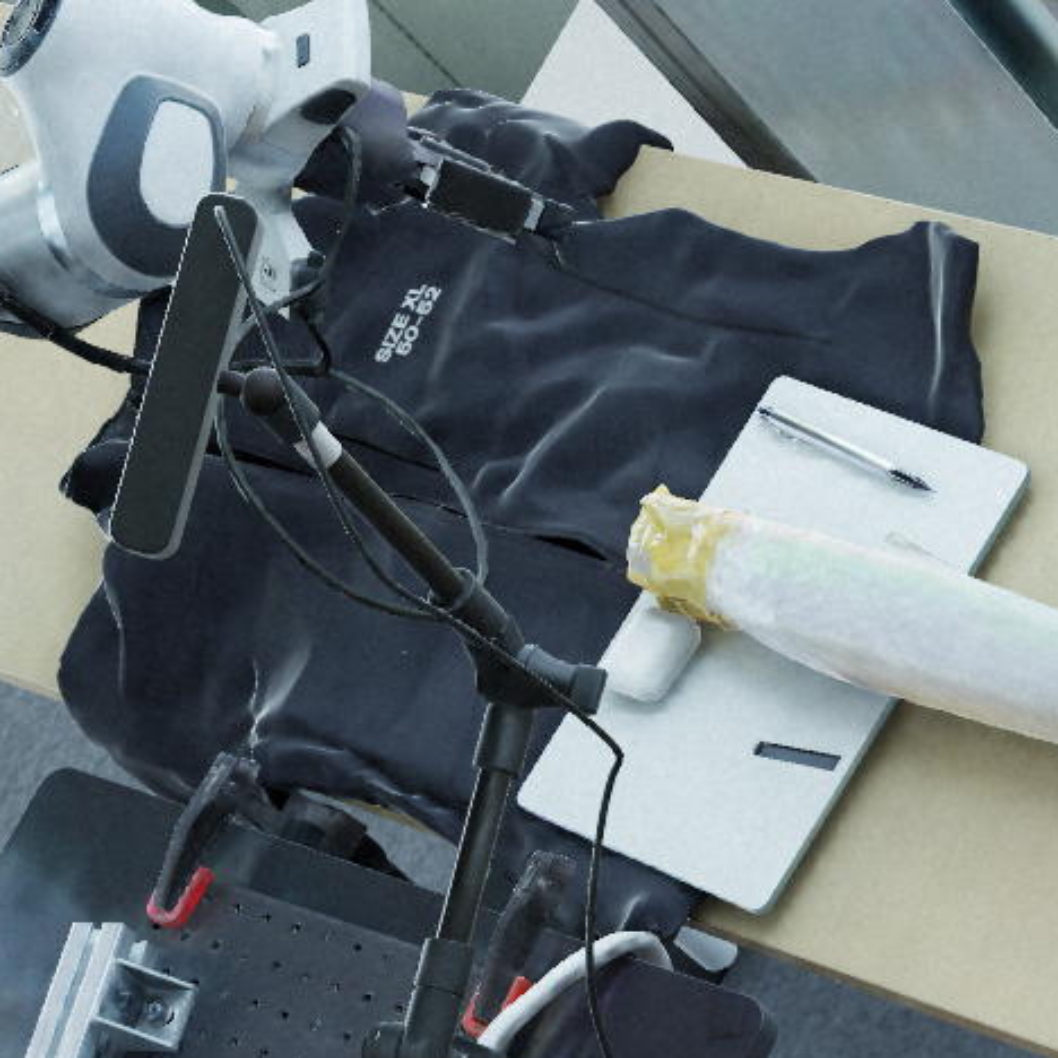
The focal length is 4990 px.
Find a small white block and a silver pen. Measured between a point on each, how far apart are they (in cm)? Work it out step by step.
Small white block: pixel (670, 638), depth ~ 284.4 cm
Silver pen: pixel (762, 410), depth ~ 290.6 cm
Difference across the image ~ 14.5 cm
Depth difference = 290.6 - 284.4 = 6.2 cm
Straight-line distance = sqrt(difference across the image**2 + depth difference**2) = sqrt(14.5**2 + 6.2**2) = 15.8 cm
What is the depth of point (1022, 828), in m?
2.706
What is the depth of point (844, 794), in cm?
278.3
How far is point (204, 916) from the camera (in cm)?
291.6
